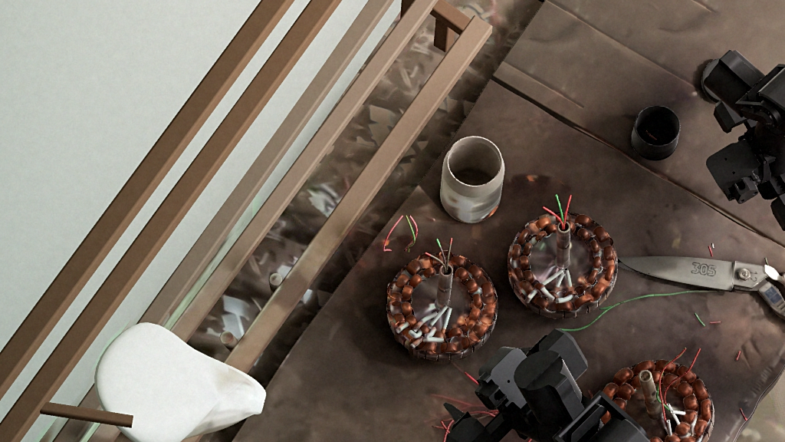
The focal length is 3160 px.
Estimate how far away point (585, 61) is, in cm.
406.4
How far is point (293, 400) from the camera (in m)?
3.879
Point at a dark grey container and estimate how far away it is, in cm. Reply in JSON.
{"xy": [659, 117], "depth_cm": 402.3}
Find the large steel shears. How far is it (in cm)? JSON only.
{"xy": [665, 269], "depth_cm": 395.1}
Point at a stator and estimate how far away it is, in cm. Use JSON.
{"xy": [583, 275], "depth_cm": 390.7}
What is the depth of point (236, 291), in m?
3.959
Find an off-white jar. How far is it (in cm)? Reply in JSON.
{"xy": [467, 197], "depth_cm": 389.7}
